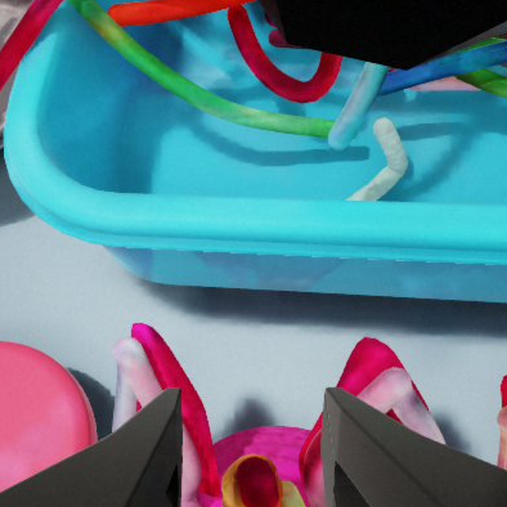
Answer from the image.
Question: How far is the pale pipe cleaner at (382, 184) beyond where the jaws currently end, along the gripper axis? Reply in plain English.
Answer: Approx. 12.8 centimeters.

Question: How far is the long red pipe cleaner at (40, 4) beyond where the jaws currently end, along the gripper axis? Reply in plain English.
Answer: Approx. 12.3 centimeters.

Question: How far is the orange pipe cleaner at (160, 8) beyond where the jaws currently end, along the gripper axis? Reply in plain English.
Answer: Approx. 13.9 centimeters.

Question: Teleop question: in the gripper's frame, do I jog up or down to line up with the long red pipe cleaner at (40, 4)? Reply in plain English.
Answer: The gripper should go up.

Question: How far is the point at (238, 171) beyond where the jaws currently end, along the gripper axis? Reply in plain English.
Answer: Approx. 14.9 centimeters.

